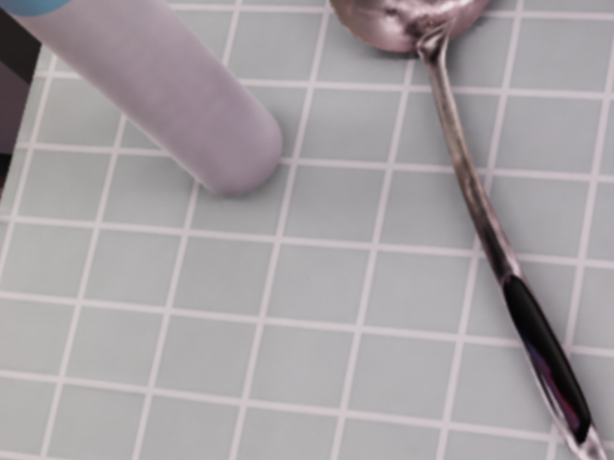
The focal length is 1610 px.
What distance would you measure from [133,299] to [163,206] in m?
0.047

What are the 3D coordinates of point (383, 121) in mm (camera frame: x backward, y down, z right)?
(-739, -50, 35)

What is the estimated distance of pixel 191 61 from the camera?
66.5 cm

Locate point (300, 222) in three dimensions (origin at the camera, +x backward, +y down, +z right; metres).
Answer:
(-0.737, -0.003, -0.003)

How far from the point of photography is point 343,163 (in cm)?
74.0

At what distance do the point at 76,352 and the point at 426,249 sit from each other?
0.569 ft

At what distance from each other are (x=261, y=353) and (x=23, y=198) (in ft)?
0.515

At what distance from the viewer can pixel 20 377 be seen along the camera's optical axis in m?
0.762

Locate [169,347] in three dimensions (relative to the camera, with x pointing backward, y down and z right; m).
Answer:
(-0.739, 0.054, -0.063)

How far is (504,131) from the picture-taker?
71.6cm

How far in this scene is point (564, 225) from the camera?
0.690m

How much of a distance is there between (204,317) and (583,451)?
0.623ft

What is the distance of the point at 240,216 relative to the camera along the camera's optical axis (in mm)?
749

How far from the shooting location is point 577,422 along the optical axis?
64.7cm

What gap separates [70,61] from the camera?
24.84 inches

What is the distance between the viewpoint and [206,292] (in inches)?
29.21

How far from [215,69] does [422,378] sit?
0.158 metres

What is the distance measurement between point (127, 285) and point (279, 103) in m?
0.111
